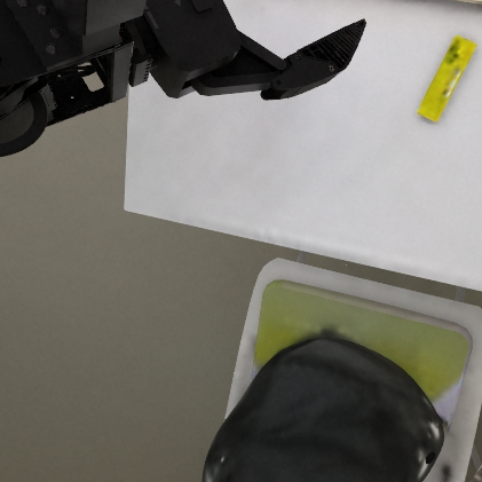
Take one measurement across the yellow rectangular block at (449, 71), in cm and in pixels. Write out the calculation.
Real size ≈ 8.7 cm
Endpoints: (426, 117), (466, 39)
Size in pixels = sqrt((466 - 426)^2 + (117 - 39)^2) = 88 px
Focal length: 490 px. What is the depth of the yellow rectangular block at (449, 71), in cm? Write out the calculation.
Distance from the camera = focal length * real size / size in pixels = 490 * 8.7 / 88 = 48.4 cm
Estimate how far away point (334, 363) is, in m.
0.845
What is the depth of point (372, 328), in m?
0.889
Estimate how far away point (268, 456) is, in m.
0.826
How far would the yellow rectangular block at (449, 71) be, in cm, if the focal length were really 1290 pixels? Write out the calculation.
Distance from the camera = focal length * real size / size in pixels = 1290 * 8.7 / 88 = 127.5 cm
